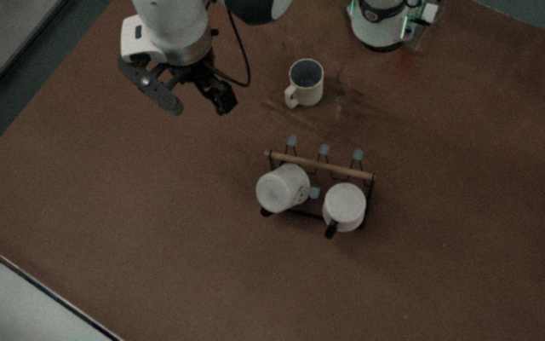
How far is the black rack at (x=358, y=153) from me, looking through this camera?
1.4 m or so.
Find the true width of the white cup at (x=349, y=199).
Something like 0.1 m.
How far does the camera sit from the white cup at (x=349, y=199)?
The white cup at (x=349, y=199) sits about 1.3 m away.
